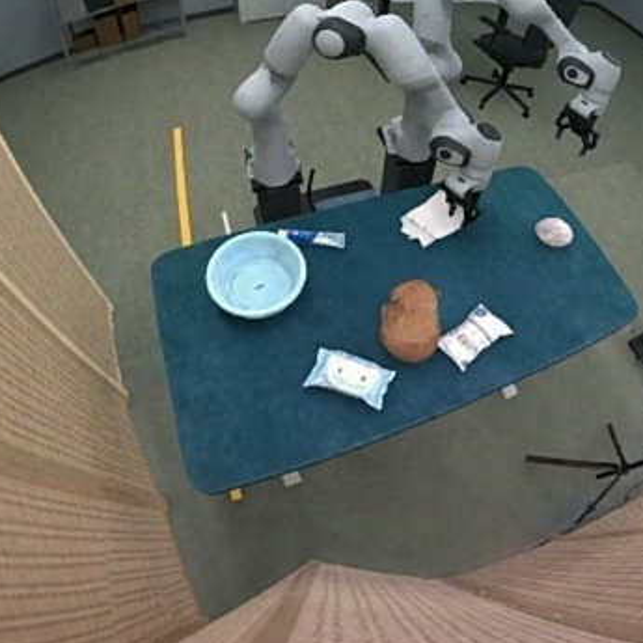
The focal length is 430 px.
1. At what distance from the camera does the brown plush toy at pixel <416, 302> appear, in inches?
37.1
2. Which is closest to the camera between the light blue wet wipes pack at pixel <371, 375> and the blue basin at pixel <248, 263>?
light blue wet wipes pack
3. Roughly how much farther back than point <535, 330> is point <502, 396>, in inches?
26.5
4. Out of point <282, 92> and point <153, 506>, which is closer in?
point <282, 92>
